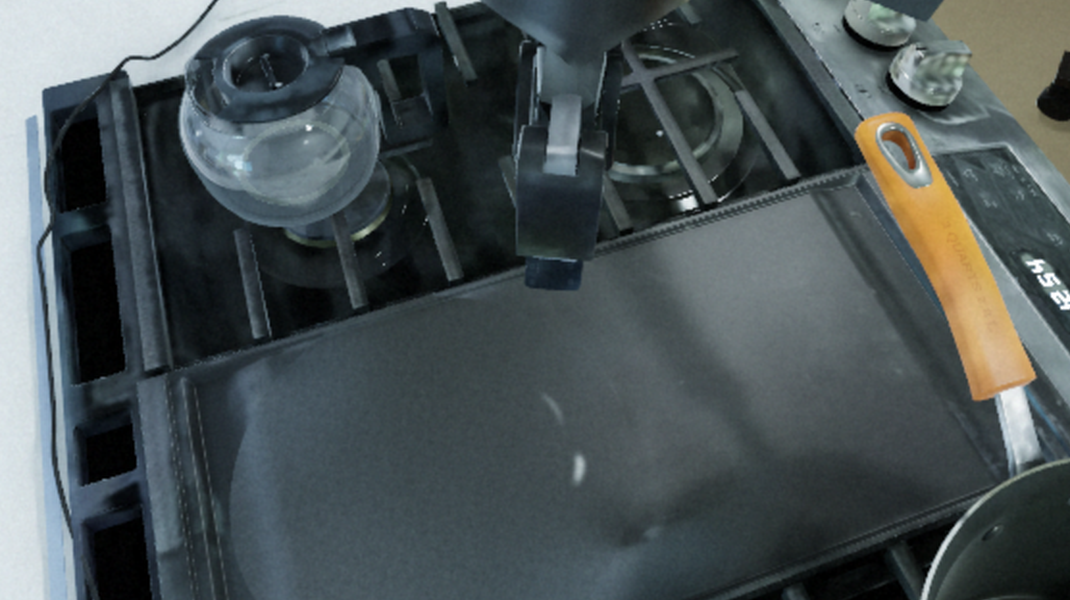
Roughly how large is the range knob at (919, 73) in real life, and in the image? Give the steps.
Actual size ~ 5.4 cm
Opposite edges: (891, 73), (962, 73)
Size in pixels = 962 - 891 = 71 px
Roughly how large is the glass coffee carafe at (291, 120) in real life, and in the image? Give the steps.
Actual size ~ 16.8 cm
Opposite edges: (179, 127), (447, 111)
Size in pixels = sqrt((447 - 179)**2 + (127 - 111)**2) = 268 px
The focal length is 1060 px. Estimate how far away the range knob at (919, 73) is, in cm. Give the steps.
Distance = focal length * actual size / size in pixels = 1060 * 5.4 / 71 = 80.6 cm
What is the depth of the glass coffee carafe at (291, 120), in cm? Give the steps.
Distance = focal length * actual size / size in pixels = 1060 * 16.8 / 268 = 66.4 cm
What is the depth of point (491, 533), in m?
0.56
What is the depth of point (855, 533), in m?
0.56
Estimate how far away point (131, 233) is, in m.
0.68
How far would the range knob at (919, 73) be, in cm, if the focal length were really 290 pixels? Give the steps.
Distance = focal length * actual size / size in pixels = 290 * 5.4 / 71 = 22.1 cm
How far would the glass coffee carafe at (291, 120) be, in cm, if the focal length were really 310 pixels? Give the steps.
Distance = focal length * actual size / size in pixels = 310 * 16.8 / 268 = 19.4 cm
